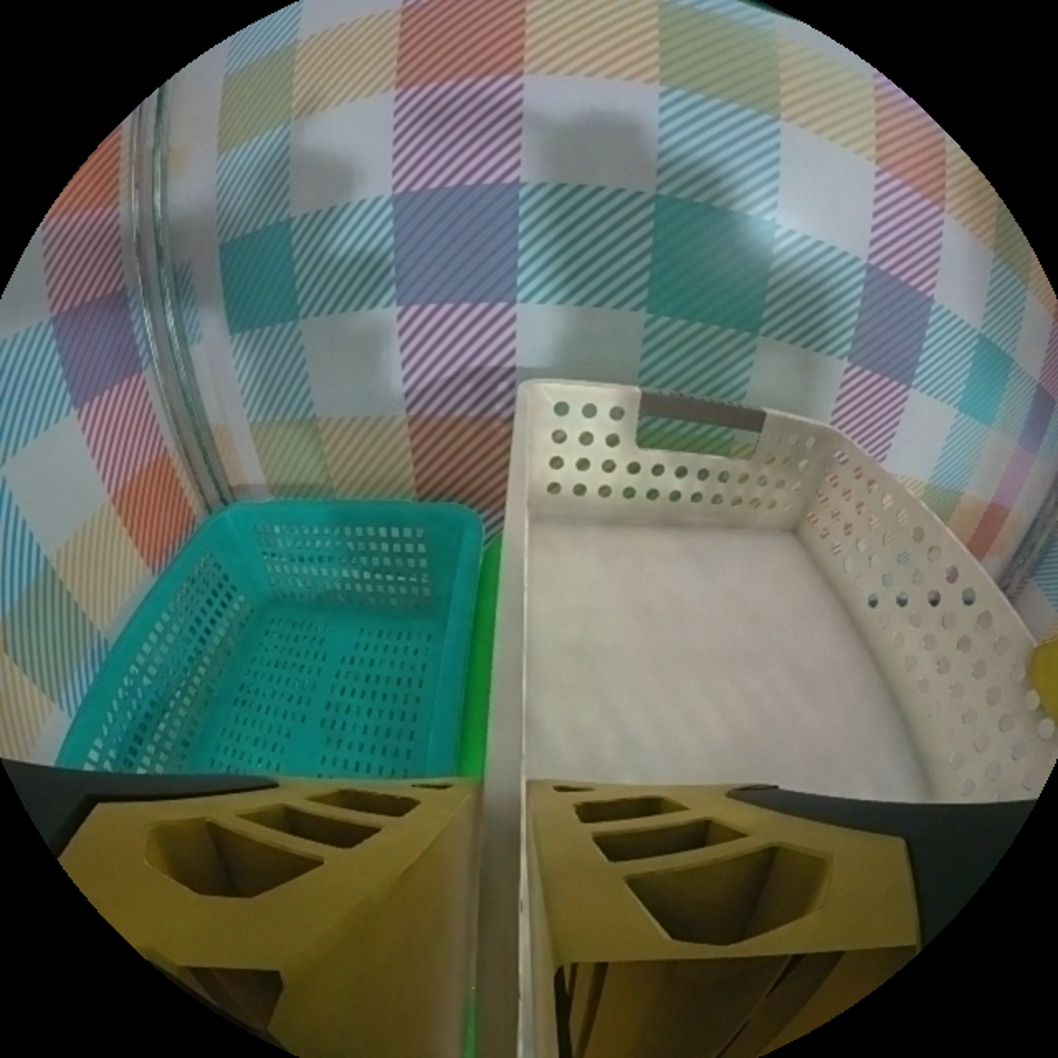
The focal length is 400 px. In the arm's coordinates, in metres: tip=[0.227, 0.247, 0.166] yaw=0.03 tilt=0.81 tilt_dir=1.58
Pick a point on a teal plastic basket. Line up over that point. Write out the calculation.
Teal plastic basket: at (453, 627)
Spot straight below the gripper: (513, 864)
Error right in the picture ≈ -0.035 m
Error up in the picture ≈ 0.115 m
Picture right, in the arm's axes = (cos(yaw), sin(yaw)) = (cos(0.03), sin(0.03)) = (1.000, 0.030)
Picture up, in the arm's axes = (-sin(yaw), cos(yaw)) = (-0.030, 1.000)
Move = error right · picture right + error up · picture up = -0.035 · (1.000, 0.030) + 0.115 · (-0.030, 1.000) = (-0.038, 0.114) m
Target = tip + move = (0.227, 0.247) + (-0.038, 0.114) = (0.189, 0.361) m
Length of the move = √((-0.038)² + 0.114²) = 0.120 m
Already lined up (within 0.02 m)? 0.120 ≥ 0.02, so no
